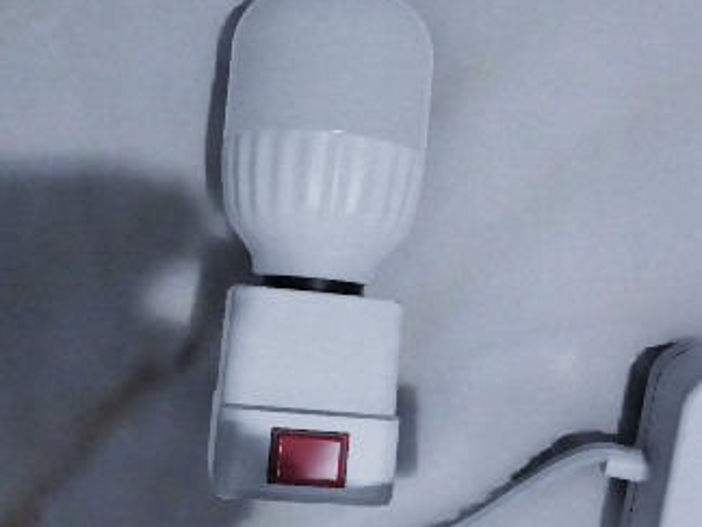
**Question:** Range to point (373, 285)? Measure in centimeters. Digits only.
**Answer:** 26.2

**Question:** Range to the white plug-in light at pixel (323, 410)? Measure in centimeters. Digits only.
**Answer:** 19.8

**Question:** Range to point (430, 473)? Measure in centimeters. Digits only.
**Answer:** 27.7

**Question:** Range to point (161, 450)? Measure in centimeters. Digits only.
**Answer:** 27.3

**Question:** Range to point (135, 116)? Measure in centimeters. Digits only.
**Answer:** 24.8

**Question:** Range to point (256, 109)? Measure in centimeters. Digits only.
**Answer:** 20.1

